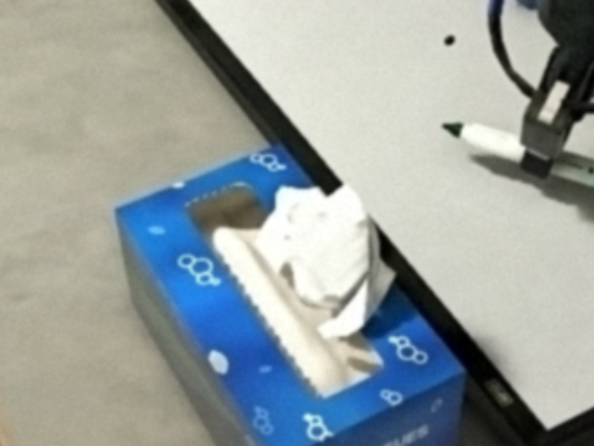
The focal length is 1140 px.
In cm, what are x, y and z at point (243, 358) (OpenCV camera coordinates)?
(-3.0, 7.7, 64.0)

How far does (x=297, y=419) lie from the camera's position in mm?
609

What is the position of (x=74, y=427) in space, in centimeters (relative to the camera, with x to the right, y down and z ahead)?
(-14.1, 13.0, 72.1)

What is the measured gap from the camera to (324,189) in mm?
842

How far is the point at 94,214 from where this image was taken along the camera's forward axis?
2.806ft

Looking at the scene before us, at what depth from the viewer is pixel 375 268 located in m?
0.638

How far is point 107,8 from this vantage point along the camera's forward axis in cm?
104.4

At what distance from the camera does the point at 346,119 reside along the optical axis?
2.959ft

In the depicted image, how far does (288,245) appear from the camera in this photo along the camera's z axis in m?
0.695

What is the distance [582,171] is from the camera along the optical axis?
80.0 centimetres
